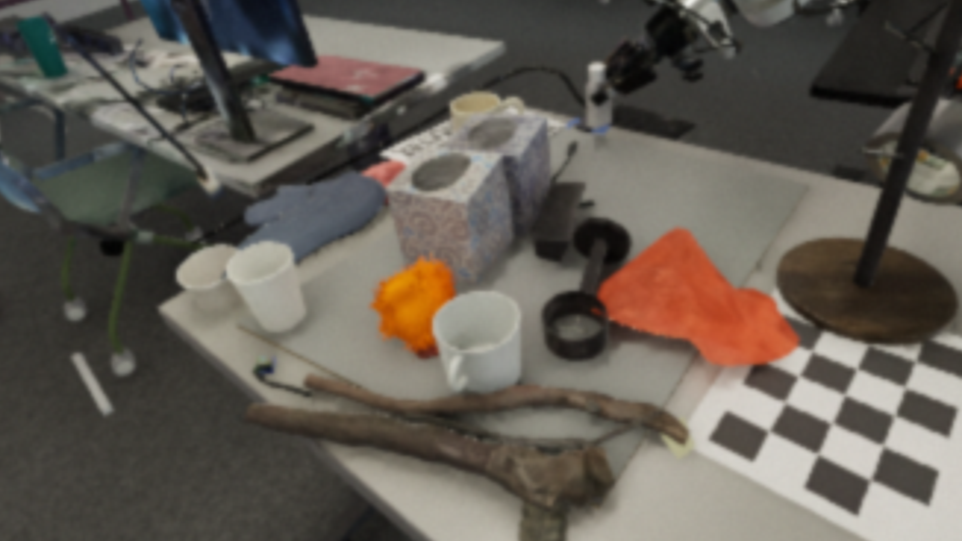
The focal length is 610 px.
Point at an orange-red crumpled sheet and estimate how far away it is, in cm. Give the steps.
Pixel: (683, 274)
Opposite edges: (632, 262), (761, 364)
Size in pixels = sqrt((761 - 632)**2 + (364 - 262)**2) = 164 px
True size ~ 17.5 cm
Depth = focal length * true size / size in pixels = 610 * 17.5 / 164 = 65.1 cm
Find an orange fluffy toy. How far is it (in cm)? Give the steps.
Pixel: (398, 310)
Opposite edges: (401, 337), (424, 259)
Size in pixels = sqrt((424 - 401)**2 + (337 - 259)**2) = 81 px
True size ~ 9.0 cm
Depth = focal length * true size / size in pixels = 610 * 9.0 / 81 = 67.8 cm
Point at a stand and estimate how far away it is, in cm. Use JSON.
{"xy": [825, 292], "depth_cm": 67.9}
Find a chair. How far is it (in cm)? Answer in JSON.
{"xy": [89, 186], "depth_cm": 171.9}
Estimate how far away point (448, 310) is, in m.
0.654
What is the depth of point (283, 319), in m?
0.746
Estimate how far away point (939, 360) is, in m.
0.604
